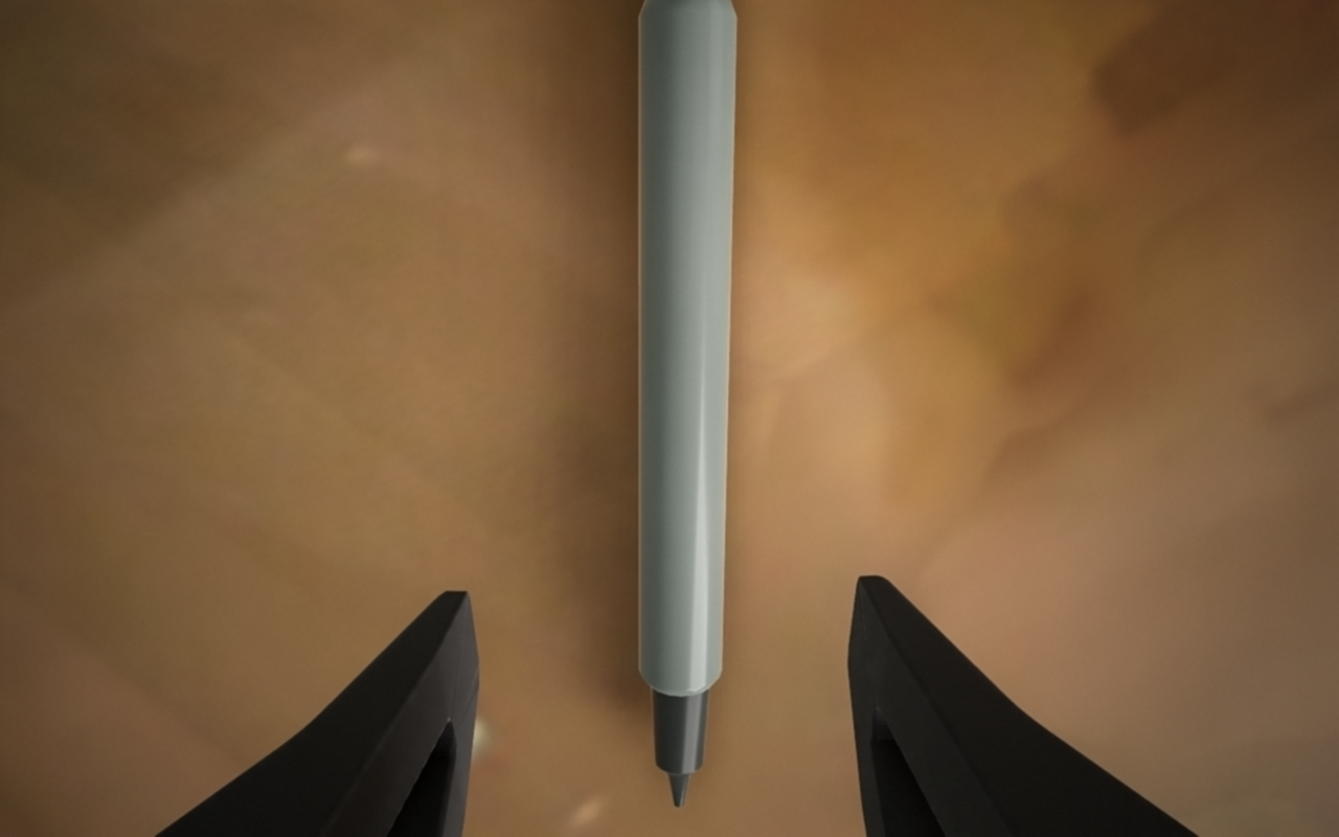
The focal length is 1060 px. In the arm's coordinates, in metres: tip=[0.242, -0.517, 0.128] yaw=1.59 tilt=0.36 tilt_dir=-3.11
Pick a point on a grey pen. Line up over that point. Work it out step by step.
Grey pen: pixel (697, 307)
Where the gripper would land: (664, 533)
Error right in the image ≈ 0.005 m
Error up in the image ≈ 0.033 m
Image right, in the arm's axes = (cos(yaw), sin(yaw)) = (cos(1.59), sin(1.59)) = (-0.019, 1.000)
Image up, in the arm's axes = (-sin(yaw), cos(yaw)) = (-1.000, -0.019)
Move = error right × image right + error up × image up = 0.005 × (-0.019, 1.000) + 0.033 × (-1.000, -0.019) = (-0.033, 0.004) m
Goal = tip + move = (0.242, -0.517) + (-0.033, 0.004) = (0.209, -0.513) m
Distance to move = √((-0.033)² + 0.004²) = 0.033 m
Lined up already (within 0.02 m)? 0.033 ≥ 0.02, so no
